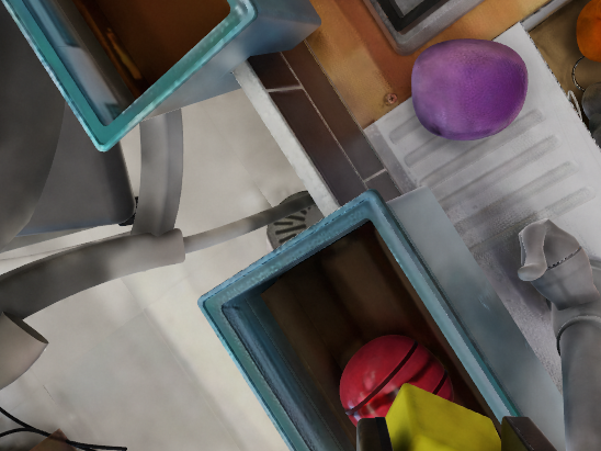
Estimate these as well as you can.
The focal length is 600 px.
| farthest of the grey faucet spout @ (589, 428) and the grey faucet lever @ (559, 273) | grey faucet lever |
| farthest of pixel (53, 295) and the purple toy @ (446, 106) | pixel (53, 295) |
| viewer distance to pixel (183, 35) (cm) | 29 |
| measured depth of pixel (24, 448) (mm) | 1567 |
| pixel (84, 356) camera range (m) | 1.39 |
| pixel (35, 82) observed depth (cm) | 48 |
